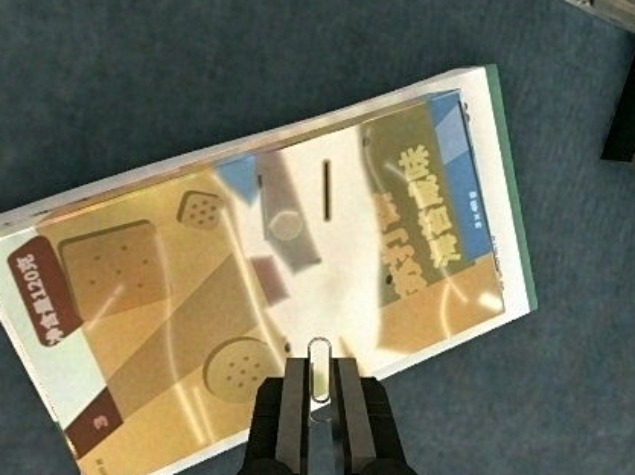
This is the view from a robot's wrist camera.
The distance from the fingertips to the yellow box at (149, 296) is 2.3 in.
